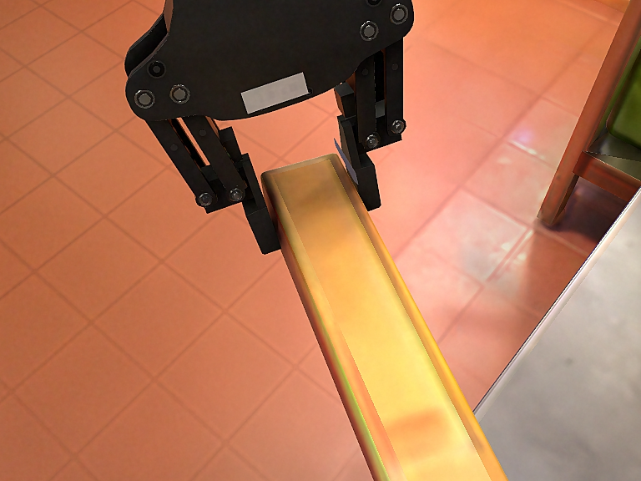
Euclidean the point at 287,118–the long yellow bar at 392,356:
1131 millimeters
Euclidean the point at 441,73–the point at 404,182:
307 millimeters
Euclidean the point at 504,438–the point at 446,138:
944 millimeters
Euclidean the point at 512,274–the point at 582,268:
660 millimeters
